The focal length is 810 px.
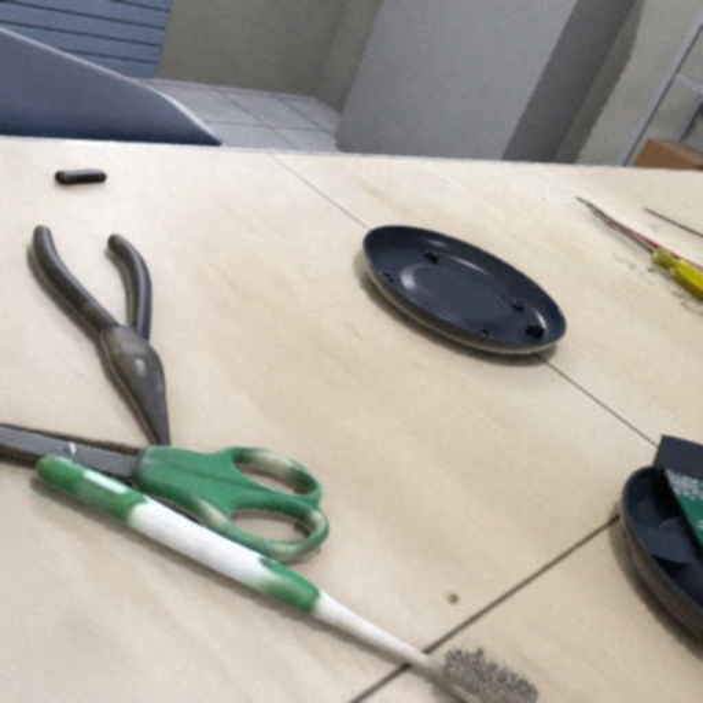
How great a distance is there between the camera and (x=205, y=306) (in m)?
0.43

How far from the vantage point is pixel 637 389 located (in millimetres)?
544

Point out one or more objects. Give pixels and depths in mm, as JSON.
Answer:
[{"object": "green-handled scissors", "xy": [172, 471], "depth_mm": 303}, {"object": "dark round cover", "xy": [455, 276], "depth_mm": 578}, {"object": "black pliers", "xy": [151, 389], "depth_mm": 341}, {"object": "yellow-handled screwdriver", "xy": [683, 279], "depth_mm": 769}]

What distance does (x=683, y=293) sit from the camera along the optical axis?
30.26 inches

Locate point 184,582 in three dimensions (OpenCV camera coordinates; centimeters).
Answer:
(-5.7, 7.8, 27.4)

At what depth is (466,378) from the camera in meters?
0.47

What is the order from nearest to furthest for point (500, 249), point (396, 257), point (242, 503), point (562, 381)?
point (242, 503)
point (562, 381)
point (396, 257)
point (500, 249)

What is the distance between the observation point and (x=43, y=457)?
0.29 metres

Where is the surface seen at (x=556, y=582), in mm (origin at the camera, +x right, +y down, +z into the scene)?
(88, 99, 345)

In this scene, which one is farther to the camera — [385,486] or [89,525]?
[385,486]

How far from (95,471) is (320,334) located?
0.18 metres

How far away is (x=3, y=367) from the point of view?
1.088 feet

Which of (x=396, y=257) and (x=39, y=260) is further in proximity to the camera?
(x=396, y=257)

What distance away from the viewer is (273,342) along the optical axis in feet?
1.39

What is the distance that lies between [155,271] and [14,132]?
0.616 ft

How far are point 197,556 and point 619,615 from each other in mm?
183

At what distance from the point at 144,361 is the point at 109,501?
0.284 feet

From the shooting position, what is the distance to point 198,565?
28.3 centimetres
